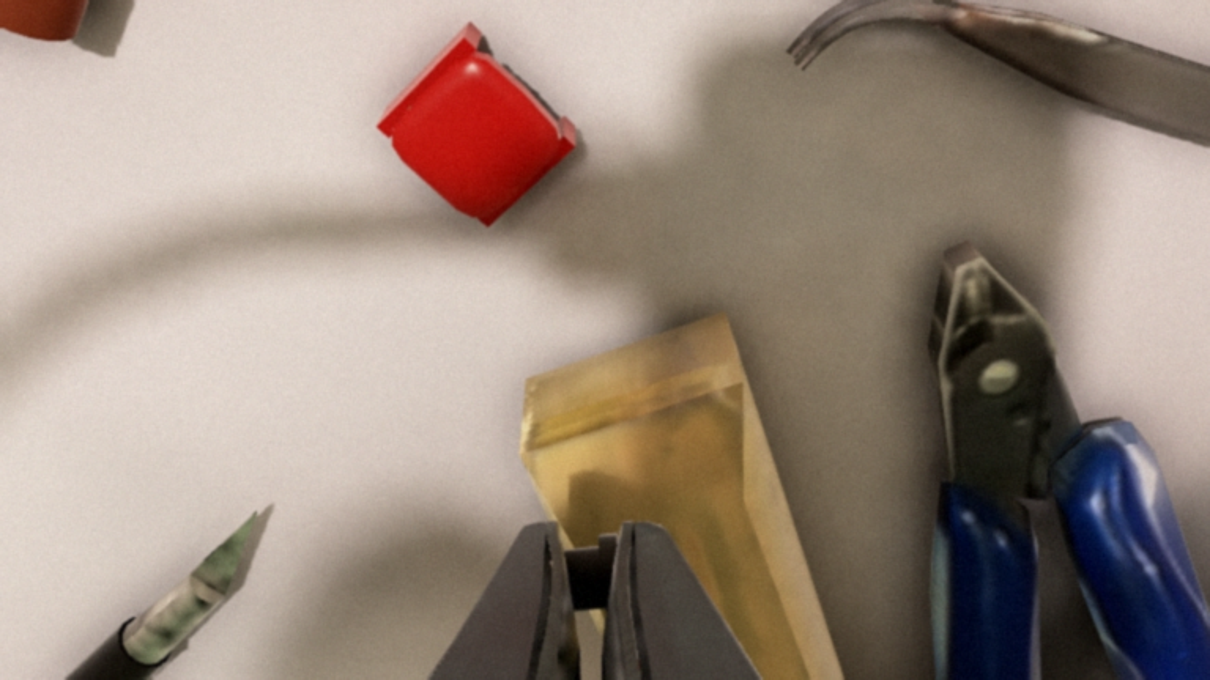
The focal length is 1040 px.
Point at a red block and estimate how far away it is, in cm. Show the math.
Position in the image: (492, 118)
Edges: (419, 74), (532, 187)
Apparent span = √((532 - 419)² + (187 - 74)²) = 160 px
Real span ≈ 1.7 cm
Depth = focal length · real span / apparent span = 1040 · 1.7 / 160 = 11.1 cm
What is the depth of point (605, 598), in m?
0.092
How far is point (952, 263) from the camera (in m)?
0.127
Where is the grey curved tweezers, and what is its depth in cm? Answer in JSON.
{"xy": [1119, 62], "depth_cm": 11.4}
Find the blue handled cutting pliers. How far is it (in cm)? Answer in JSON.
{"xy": [996, 638], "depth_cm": 15.2}
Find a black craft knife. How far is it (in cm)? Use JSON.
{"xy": [148, 652], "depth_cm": 15.2}
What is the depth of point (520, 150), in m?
0.113
